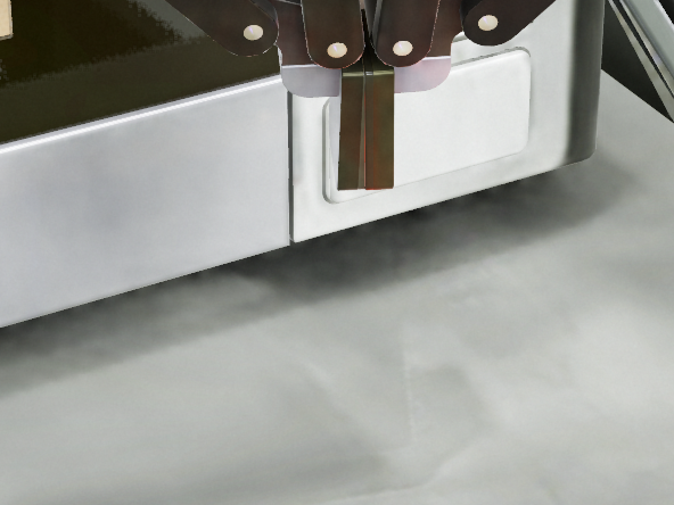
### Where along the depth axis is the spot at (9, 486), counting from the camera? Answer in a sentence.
I'd estimate 70.5 cm.

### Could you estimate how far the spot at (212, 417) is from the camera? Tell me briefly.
Roughly 73.4 cm.

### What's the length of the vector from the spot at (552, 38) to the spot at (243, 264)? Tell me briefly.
Close to 12.1 cm.

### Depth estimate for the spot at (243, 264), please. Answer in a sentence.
The depth is 80.8 cm.

